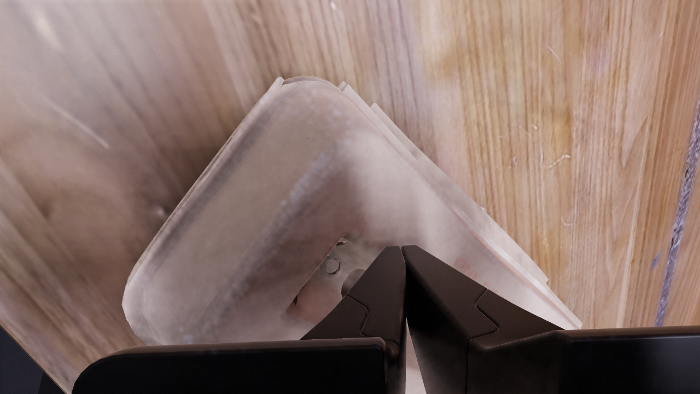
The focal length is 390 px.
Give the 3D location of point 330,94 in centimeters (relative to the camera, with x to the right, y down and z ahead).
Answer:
(-0.6, -3.2, 12.3)

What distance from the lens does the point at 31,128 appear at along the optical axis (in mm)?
126

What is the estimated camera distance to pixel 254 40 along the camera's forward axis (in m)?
0.148

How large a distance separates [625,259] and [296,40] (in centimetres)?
36.2

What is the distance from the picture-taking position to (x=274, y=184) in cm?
11.0

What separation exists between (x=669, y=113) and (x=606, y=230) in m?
0.101

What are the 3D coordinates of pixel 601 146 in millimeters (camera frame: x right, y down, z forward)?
(178, -36, 279)

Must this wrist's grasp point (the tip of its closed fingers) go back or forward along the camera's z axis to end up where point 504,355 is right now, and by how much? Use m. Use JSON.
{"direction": "back", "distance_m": 0.064}

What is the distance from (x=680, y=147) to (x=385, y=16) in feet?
1.035

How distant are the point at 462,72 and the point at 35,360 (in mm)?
225

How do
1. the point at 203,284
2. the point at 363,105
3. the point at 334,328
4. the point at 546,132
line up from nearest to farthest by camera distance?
the point at 334,328 < the point at 203,284 < the point at 363,105 < the point at 546,132

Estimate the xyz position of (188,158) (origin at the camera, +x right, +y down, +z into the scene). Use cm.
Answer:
(-6.2, -1.5, 15.2)

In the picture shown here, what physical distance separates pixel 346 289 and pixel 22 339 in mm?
127

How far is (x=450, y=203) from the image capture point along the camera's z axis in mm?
172

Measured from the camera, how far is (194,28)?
137mm

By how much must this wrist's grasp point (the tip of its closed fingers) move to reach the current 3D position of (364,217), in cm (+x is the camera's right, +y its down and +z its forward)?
(-0.9, -1.3, 0.6)

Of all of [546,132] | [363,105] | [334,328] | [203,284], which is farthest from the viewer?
[546,132]

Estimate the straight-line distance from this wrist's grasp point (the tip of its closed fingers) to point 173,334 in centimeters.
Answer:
6.6

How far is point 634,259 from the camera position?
37.0 cm

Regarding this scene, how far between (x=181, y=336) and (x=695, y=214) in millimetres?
495

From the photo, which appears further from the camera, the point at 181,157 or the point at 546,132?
the point at 546,132

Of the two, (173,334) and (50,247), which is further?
(50,247)

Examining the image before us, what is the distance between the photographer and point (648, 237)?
367mm

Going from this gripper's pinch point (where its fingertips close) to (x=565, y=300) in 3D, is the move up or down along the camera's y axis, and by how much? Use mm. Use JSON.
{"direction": "down", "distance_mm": 69}

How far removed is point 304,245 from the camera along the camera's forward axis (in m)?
0.109

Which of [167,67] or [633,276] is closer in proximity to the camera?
[167,67]

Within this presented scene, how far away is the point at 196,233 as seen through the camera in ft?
0.391
